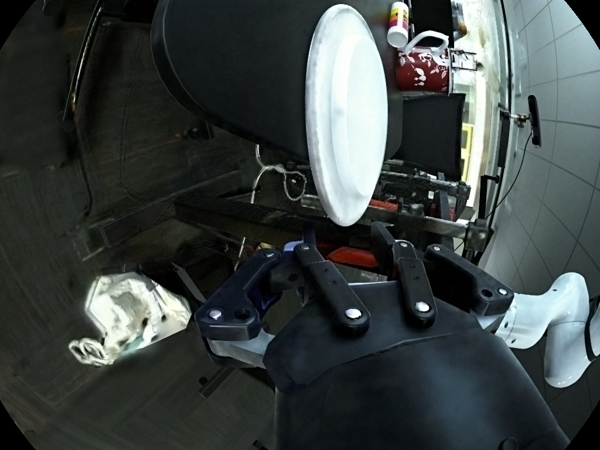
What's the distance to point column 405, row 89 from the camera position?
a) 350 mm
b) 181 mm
a
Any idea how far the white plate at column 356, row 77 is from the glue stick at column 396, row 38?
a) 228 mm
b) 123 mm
a
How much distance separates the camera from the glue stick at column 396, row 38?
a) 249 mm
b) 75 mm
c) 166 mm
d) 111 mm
a
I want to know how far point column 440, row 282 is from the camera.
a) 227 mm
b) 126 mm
b
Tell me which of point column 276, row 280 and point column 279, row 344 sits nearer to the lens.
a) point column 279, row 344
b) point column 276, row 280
a
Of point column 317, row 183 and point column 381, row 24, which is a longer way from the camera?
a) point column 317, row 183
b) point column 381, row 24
b
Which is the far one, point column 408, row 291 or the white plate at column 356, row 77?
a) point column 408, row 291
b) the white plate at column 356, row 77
b
